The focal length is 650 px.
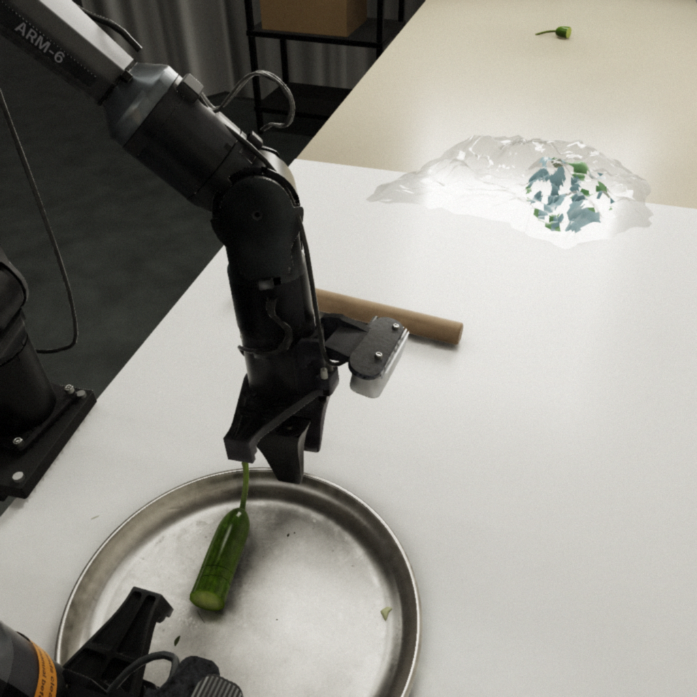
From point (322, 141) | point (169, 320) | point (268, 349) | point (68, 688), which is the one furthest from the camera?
point (322, 141)

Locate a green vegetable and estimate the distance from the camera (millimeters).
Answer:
(225, 556), 497 millimeters

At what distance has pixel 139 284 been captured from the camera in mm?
2105

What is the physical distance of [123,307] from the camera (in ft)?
6.609

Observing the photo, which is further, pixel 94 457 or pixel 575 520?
pixel 94 457

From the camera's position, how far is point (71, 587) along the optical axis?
506 millimetres

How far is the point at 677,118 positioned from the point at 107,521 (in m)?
1.204

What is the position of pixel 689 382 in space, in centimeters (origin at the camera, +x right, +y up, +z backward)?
(35.5, -3.6, -67.3)

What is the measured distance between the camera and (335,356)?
45.4cm

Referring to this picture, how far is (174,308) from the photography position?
775mm

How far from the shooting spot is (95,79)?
1.220 feet

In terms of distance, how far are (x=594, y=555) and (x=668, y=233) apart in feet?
1.811

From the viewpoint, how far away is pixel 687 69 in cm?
141.8

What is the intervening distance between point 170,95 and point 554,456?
1.462ft

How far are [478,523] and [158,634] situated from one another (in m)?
0.267

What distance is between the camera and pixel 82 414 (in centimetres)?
63.0

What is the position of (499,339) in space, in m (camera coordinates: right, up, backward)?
(0.171, 0.010, -0.727)

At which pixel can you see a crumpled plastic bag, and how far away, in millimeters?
(497, 174), 1006 millimeters

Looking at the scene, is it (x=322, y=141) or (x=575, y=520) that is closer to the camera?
(x=575, y=520)
